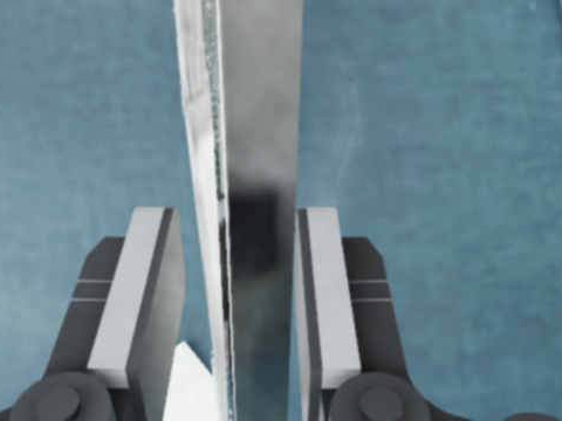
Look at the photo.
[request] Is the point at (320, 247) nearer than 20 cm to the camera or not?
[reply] yes
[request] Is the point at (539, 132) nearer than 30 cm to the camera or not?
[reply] no
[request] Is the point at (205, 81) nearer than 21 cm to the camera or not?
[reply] no
